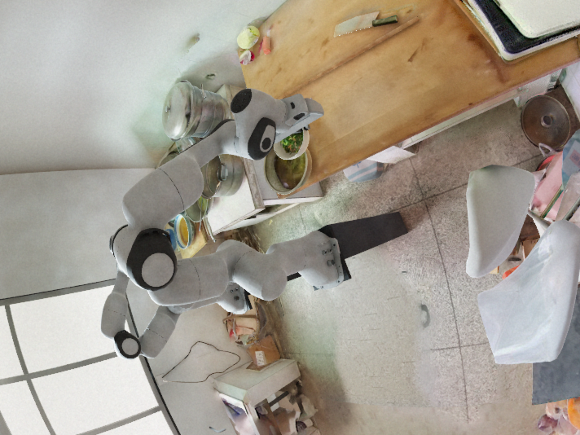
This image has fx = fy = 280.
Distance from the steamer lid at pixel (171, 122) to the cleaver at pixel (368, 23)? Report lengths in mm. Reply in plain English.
Best guess: 1101 millimetres.
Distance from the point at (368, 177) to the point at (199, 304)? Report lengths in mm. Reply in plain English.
Best guess: 1171 millimetres.
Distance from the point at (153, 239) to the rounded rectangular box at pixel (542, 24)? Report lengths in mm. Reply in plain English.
Best guess: 1050 millimetres.
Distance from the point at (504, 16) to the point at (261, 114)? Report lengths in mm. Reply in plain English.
Best guess: 740 millimetres.
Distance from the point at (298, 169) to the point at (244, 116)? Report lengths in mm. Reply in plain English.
Best guess: 455 millimetres.
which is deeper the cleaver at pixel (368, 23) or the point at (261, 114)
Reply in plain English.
The cleaver at pixel (368, 23) is more distant.
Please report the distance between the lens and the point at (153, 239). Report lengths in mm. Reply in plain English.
It's roughly 468 millimetres from the lens.
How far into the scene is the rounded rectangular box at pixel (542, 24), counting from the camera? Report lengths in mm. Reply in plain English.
The camera is 369 millimetres from the rounded rectangular box at pixel (542, 24).
